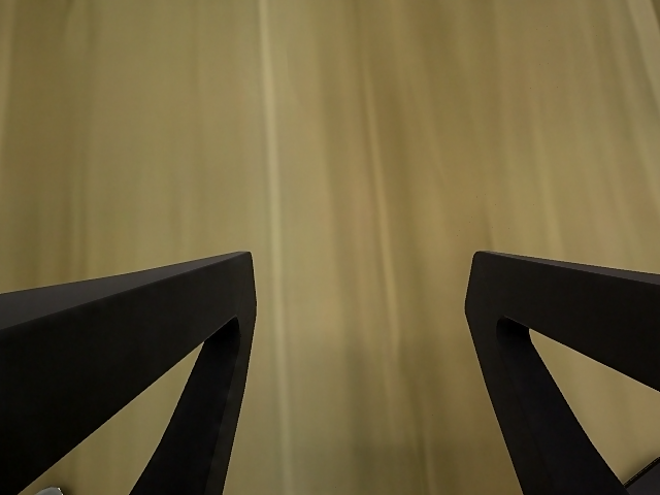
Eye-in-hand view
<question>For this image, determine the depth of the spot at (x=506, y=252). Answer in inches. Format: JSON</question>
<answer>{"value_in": 6}</answer>
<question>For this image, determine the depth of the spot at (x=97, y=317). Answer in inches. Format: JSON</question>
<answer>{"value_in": 1}</answer>
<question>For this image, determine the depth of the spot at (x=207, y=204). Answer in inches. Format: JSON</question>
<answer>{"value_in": 7}</answer>
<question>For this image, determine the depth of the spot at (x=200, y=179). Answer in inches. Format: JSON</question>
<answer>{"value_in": 7}</answer>
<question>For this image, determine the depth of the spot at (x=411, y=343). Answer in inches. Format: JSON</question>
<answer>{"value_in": 6}</answer>
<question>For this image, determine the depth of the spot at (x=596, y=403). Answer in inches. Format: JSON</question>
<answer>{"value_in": 5}</answer>
